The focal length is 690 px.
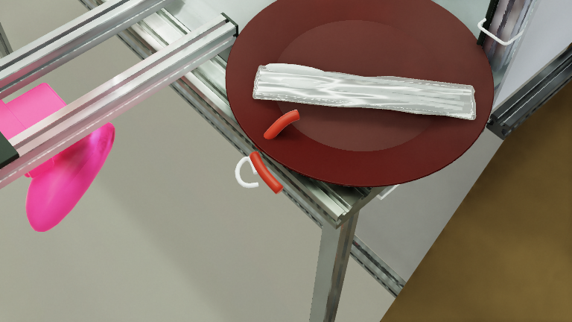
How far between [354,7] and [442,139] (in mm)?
231

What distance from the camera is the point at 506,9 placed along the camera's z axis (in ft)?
2.623

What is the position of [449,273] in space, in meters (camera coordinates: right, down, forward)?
(0.254, 0.175, 1.071)

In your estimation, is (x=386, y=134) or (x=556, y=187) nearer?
(x=386, y=134)

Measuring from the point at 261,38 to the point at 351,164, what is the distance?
21.4 centimetres

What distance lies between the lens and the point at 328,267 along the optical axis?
2.984ft

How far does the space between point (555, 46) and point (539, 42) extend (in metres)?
0.083

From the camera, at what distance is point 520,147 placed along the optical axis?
121.1cm

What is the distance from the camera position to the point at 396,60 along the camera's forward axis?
863 mm

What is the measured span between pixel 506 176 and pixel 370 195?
48.9 centimetres

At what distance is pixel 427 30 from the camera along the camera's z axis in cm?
88.7

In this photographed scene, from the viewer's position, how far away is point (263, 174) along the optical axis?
0.759 m

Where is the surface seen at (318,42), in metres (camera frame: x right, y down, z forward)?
(0.041, -0.150, 0.878)

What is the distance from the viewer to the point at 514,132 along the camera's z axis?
122.9 cm

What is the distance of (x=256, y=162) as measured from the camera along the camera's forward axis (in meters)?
0.767

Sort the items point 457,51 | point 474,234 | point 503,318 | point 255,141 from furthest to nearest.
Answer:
point 474,234
point 503,318
point 457,51
point 255,141

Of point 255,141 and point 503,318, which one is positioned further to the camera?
point 503,318

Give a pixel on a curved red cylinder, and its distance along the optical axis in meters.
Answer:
[267,177], 0.756 meters
